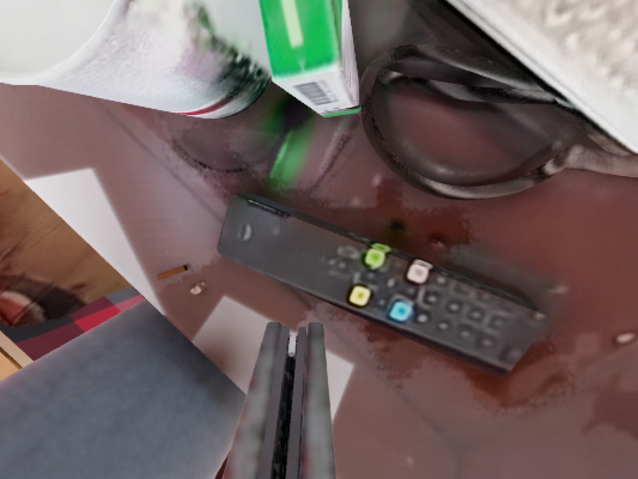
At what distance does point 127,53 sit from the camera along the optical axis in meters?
0.091

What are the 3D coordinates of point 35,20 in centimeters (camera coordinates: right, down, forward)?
(-10.8, -8.3, 12.0)

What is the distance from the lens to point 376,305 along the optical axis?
6.66 inches

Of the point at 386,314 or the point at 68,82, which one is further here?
the point at 386,314

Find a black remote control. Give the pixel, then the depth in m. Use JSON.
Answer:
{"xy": [398, 296], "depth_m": 0.165}

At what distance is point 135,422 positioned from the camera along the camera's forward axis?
0.660ft

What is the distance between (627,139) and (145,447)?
0.961 feet

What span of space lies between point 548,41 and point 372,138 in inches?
2.95

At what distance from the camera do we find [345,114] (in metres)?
0.164

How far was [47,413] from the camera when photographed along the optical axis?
0.594 feet

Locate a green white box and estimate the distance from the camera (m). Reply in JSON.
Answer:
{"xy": [327, 74], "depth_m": 0.091}

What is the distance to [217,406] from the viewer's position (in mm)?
258

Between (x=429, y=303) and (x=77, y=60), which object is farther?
(x=429, y=303)

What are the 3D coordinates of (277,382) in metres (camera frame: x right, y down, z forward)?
(-0.009, 0.031, 0.069)

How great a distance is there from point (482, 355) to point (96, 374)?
0.243m

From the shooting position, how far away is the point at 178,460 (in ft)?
0.696

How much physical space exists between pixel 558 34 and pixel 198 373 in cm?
29.9

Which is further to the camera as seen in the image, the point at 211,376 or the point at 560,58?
the point at 211,376

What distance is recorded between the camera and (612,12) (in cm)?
11.3

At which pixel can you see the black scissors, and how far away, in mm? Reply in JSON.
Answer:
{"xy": [468, 62], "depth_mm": 137}
